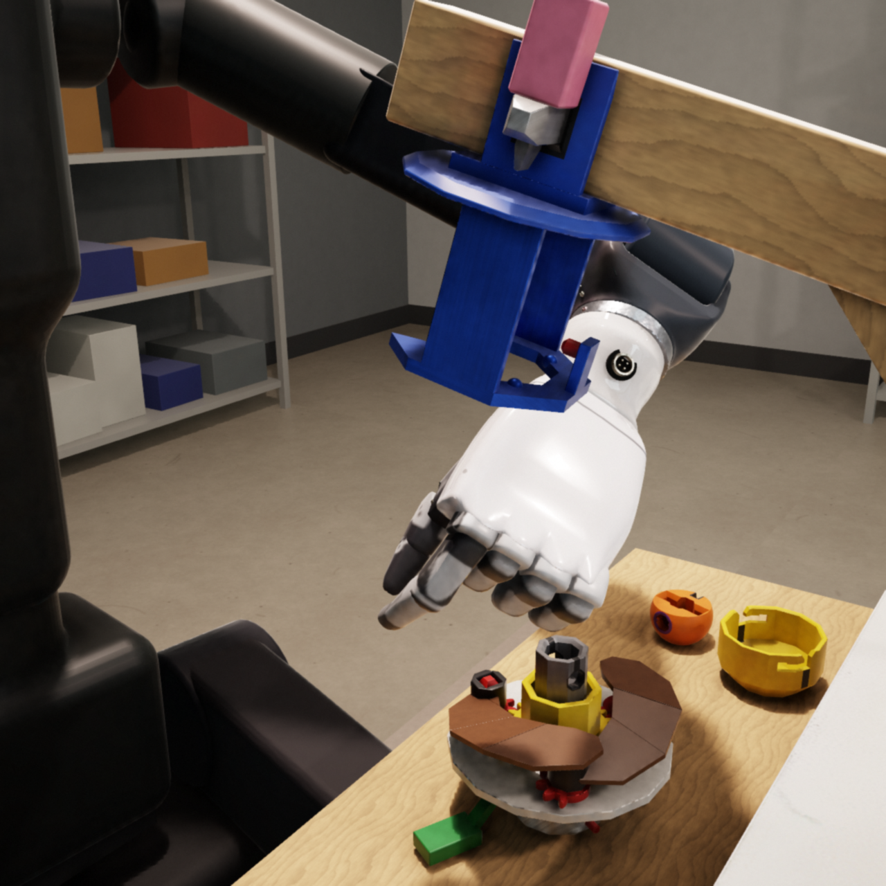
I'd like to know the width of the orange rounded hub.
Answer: 47 millimetres
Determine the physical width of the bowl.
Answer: 71 millimetres
